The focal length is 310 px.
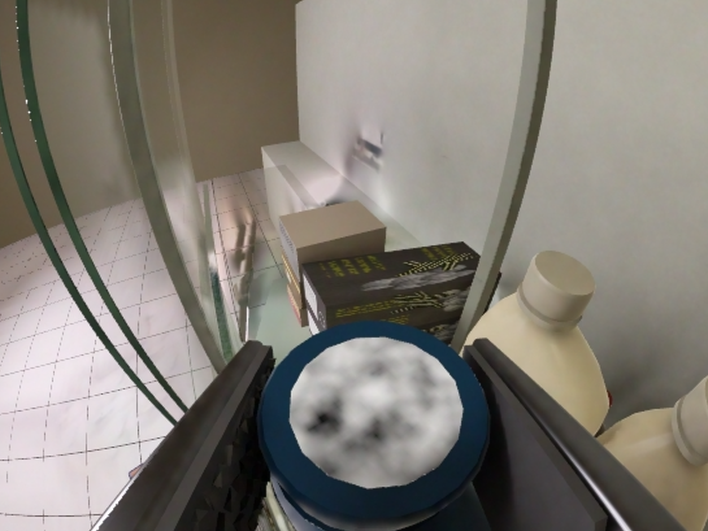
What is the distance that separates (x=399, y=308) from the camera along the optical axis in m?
0.32

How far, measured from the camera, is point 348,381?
50 millimetres

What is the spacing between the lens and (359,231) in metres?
0.36

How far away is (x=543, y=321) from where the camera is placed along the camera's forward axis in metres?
0.15

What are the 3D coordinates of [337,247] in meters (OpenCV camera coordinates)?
(-0.019, -0.020, 0.351)

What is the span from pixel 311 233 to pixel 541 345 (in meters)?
0.27

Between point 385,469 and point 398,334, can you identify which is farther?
point 398,334

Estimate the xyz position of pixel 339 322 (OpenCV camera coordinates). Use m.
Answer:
(-0.014, 0.056, 0.305)

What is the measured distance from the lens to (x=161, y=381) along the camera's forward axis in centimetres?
16.2

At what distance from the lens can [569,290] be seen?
0.14 meters

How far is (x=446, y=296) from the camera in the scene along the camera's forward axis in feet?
1.06

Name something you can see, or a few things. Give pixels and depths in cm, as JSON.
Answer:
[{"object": "small carton", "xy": [368, 234], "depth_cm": 36.0}]

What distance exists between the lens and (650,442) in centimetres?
9.8

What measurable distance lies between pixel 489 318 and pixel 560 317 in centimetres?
5.7

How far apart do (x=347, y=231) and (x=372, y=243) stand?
3.5cm

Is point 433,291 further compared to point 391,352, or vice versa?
point 433,291

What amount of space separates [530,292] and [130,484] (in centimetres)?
18.1

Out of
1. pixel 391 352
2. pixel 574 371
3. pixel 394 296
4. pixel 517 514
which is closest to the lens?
pixel 517 514
